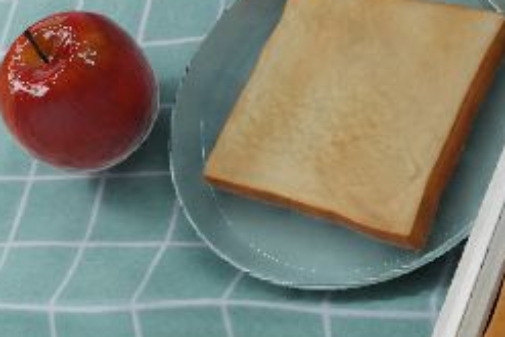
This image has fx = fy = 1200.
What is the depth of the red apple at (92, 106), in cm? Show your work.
Actual span: about 7.8 cm
Edge pixels: (20, 34), (134, 148)
Span in the image = sqrt((134 - 20)^2 + (148 - 34)^2) = 161 px
Depth = focal length * actual span / span in the image = 1200 * 7.8 / 161 = 58.1 cm
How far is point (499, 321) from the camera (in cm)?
25.7
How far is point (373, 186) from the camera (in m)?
0.506
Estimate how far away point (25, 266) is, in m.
0.596
